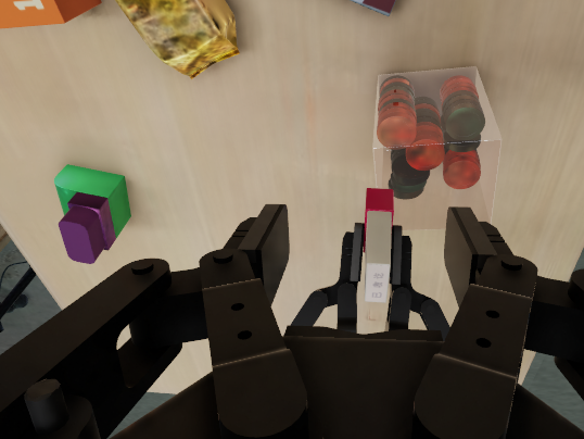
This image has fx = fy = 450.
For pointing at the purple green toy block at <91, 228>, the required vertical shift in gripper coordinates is down.
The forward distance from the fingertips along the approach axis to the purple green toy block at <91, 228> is 24.7 cm.
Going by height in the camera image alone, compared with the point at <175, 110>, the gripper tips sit lower.
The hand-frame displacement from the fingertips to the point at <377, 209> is 0.6 cm to the right, 3.8 cm down and 11.8 cm forward.
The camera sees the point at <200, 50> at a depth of 34.3 cm.
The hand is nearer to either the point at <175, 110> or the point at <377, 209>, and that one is the point at <377, 209>.
